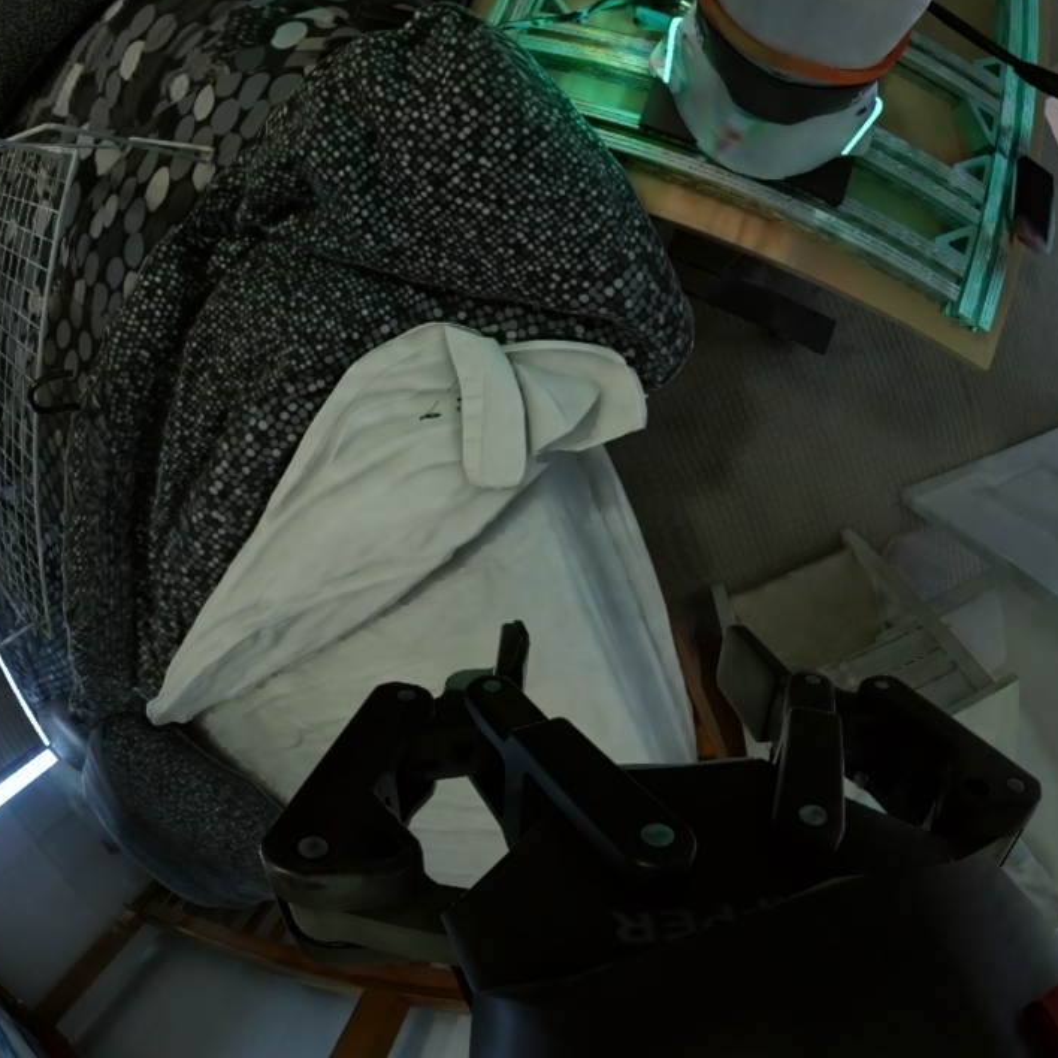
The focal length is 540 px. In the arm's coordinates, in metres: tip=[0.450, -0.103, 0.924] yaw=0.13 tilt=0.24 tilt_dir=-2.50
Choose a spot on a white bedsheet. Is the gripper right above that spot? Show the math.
White bedsheet: at (369, 517)
Where the gripper would land: (643, 387)
Error right in the image ≈ -0.227 m
Error up in the image ≈ -0.067 m
Image right, in the arm's axes = (cos(yaw), sin(yaw)) = (cos(0.13), sin(0.13)) = (0.992, 0.130)
Image up, in the arm's axes = (-sin(yaw), cos(yaw)) = (-0.130, 0.992)
Move = error right × image right + error up × image up = -0.227 × (0.992, 0.130) + (-0.067) × (-0.130, 0.992) = (-0.216, -0.096) m
New position = tip + move = (0.450, -0.103) + (-0.216, -0.096) = (0.234, -0.199) m
Distance to move = √((-0.216)² + (-0.096)²) = 0.236 m
Lined up (within 0.02 m)? 0.236 ≥ 0.02, so no
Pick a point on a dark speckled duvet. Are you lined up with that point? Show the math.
Dark speckled duvet: at (347, 206)
Where the gripper would land: (643, 387)
Error right in the image ≈ -0.223 m
Error up in the image ≈ 0.192 m
Image right, in the arm's axes = (cos(yaw), sin(yaw)) = (cos(0.13), sin(0.13)) = (0.992, 0.130)
Image up, in the arm's axes = (-sin(yaw), cos(yaw)) = (-0.130, 0.992)
Move = error right × image right + error up × image up = -0.223 × (0.992, 0.130) + 0.192 × (-0.130, 0.992) = (-0.246, 0.161) m
New position = tip + move = (0.450, -0.103) + (-0.246, 0.161) = (0.204, 0.058) m
Distance to move = √((-0.246)² + 0.161²) = 0.294 m
Lined up (within 0.02 m)? 0.294 ≥ 0.02, so no
